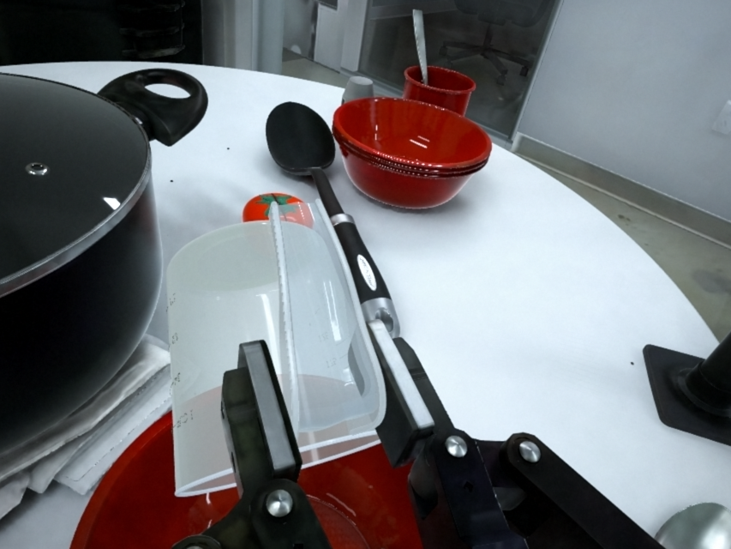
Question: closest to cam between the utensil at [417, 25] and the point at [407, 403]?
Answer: the point at [407, 403]

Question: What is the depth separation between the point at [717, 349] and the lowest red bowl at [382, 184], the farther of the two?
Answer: 13.3cm

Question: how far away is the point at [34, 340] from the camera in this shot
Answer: 21.0cm

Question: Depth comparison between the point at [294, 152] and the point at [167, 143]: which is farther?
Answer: the point at [294, 152]

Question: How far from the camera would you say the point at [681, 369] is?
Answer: 38.7cm

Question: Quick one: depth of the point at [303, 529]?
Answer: 10.2cm

